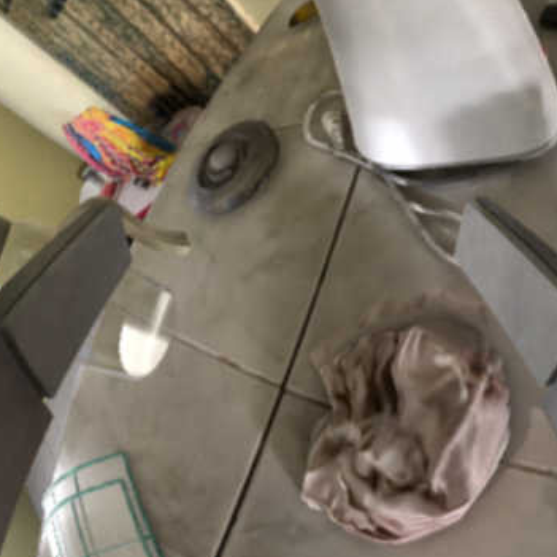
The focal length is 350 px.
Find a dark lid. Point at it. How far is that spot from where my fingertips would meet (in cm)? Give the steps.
Where the fingertips would meet: pixel (294, 229), depth: about 8.7 cm
Dark lid: pixel (213, 191), depth: about 38.0 cm
Ahead = object depth - fingertip depth = 38.0 - 8.7 = 29.3 cm
Right of the fingertips: about -9.0 cm
Down from the fingertips: about -6.1 cm
Total distance = sqrt(ahead^2 + right^2 + down^2) = sqrt(29.3^2 + (-9.0)^2 + (-6.1)^2) = 31.3 cm
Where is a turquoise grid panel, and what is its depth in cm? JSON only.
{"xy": [91, 522], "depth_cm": 23.3}
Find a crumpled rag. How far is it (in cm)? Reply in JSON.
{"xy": [362, 470], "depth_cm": 16.6}
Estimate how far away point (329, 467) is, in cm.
18.3
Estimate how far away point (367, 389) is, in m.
0.20
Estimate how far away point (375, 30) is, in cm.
17.0
